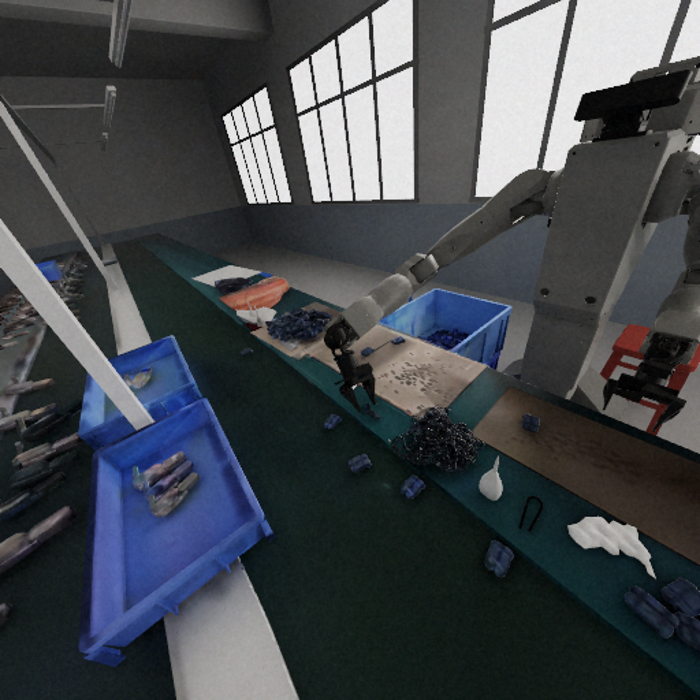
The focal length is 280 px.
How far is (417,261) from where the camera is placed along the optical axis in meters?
0.947

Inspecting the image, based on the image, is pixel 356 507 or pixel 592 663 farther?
pixel 356 507

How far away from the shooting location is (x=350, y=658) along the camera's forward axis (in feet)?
1.350

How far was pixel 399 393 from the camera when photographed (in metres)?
0.834

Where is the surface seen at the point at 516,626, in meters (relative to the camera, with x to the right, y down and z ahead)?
(0.248, 0.414, 0.415)

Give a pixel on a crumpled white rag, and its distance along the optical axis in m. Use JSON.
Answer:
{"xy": [587, 536], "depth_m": 0.470}

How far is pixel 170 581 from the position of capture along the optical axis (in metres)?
0.440

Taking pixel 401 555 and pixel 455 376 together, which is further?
pixel 455 376

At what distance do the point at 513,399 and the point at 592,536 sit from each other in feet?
1.107

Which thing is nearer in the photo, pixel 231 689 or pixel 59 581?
pixel 231 689

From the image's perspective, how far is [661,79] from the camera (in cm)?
54.8

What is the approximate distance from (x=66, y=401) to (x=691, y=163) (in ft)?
6.626

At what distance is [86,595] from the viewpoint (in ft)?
1.443

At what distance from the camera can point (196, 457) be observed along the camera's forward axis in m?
0.738

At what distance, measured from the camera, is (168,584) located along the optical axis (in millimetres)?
437

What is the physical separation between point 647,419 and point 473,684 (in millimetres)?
1878

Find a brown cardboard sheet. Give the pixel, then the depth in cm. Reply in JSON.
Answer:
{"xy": [613, 486], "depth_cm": 54.1}

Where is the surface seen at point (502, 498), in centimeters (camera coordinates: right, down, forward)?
(30.4, 29.6, 55.3)

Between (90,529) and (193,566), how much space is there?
0.820 ft
